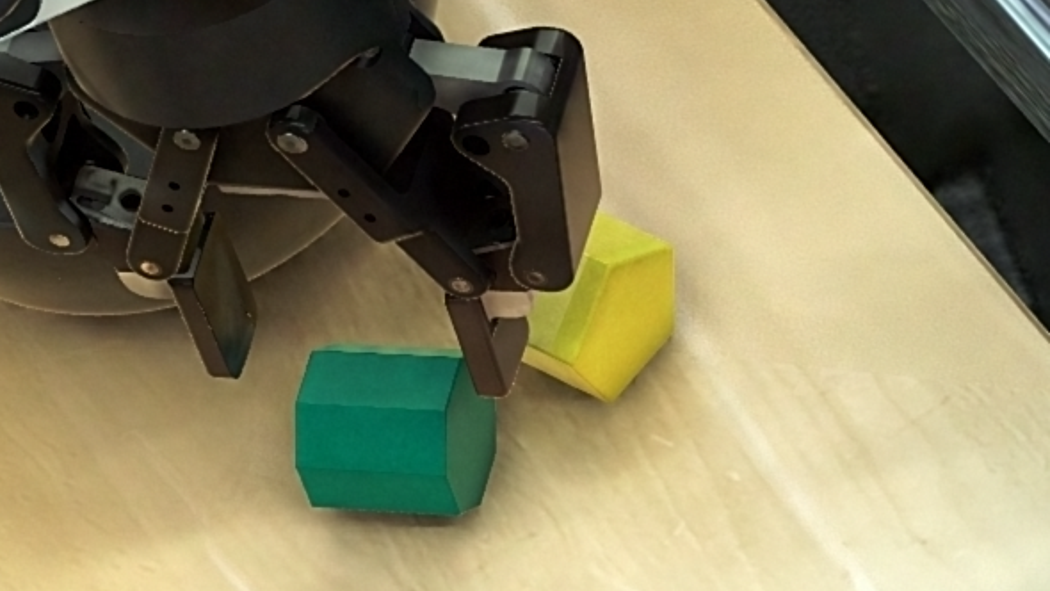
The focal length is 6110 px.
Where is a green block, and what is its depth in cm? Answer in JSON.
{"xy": [408, 397], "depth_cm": 140.5}
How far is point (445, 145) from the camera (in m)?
1.335
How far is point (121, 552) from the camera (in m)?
1.450
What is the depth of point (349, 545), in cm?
143.2
